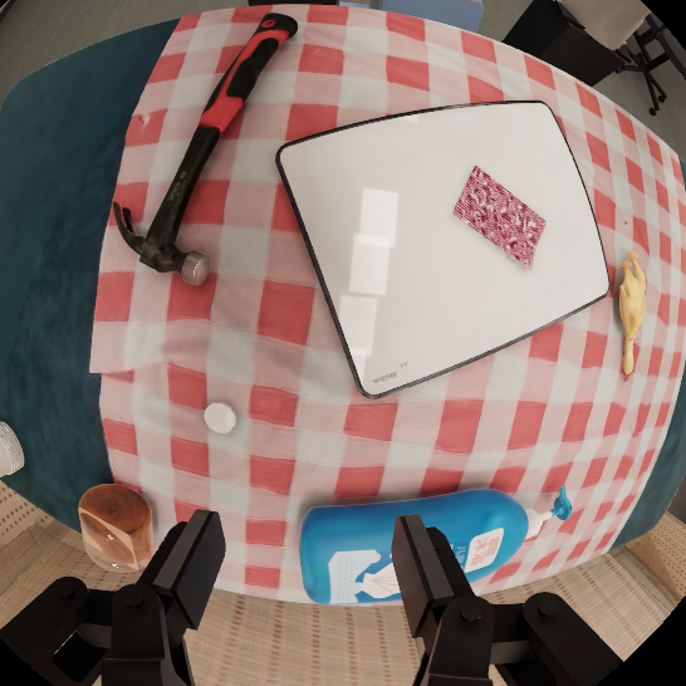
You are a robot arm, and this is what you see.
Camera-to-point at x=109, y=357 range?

Depth: 24.1 cm.

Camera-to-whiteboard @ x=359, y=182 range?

Depth: 22.7 cm.

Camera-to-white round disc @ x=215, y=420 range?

Depth: 24.9 cm.

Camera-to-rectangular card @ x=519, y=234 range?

Depth: 23.9 cm.

